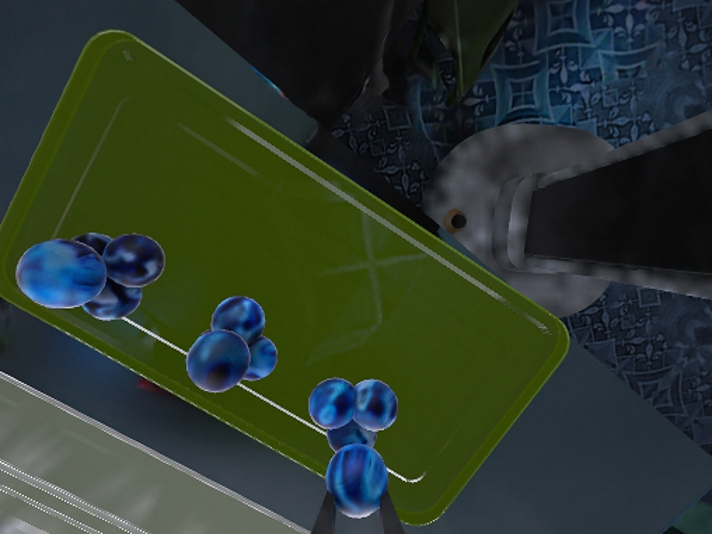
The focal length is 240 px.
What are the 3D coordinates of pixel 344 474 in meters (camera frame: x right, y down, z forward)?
(-0.005, 0.085, 0.099)

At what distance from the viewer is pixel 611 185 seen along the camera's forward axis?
1.215ft

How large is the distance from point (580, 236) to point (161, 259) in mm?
574

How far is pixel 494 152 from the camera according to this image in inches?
25.17

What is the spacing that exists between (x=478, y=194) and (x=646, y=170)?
0.338m

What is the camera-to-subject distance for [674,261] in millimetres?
279

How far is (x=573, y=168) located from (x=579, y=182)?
0.049 metres

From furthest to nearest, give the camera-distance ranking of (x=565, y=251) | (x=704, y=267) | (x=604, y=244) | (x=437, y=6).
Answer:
(x=437, y=6) → (x=565, y=251) → (x=604, y=244) → (x=704, y=267)

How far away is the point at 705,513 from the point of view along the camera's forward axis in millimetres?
356

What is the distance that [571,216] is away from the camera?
0.447 metres

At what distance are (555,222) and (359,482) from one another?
1.913ft

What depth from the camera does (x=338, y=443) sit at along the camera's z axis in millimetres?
132

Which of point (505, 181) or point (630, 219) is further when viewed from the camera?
point (505, 181)

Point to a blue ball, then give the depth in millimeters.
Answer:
(355, 498), 97 millimeters

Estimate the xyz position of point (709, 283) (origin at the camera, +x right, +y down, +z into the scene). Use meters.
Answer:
(0.370, 0.018, 0.254)

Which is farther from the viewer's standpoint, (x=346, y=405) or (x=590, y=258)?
(x=590, y=258)

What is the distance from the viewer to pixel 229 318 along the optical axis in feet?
0.402

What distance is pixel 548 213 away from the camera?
1.672 ft
